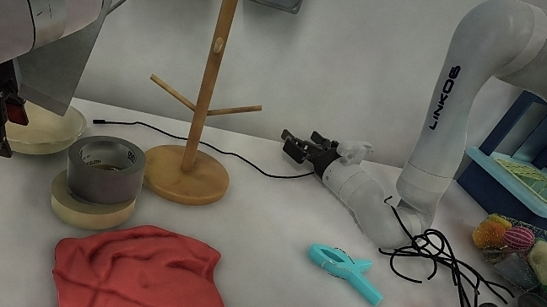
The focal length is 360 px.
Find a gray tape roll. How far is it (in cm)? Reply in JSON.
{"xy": [118, 185], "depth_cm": 46.9}
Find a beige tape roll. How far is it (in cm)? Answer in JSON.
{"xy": [95, 214], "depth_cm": 46.2}
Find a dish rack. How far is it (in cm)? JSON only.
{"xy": [511, 169], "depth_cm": 85.2}
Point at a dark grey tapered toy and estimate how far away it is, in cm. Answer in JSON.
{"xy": [510, 264], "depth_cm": 63.2}
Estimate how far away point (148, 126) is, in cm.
74.1
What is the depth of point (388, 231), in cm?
59.2
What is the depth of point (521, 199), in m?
0.76
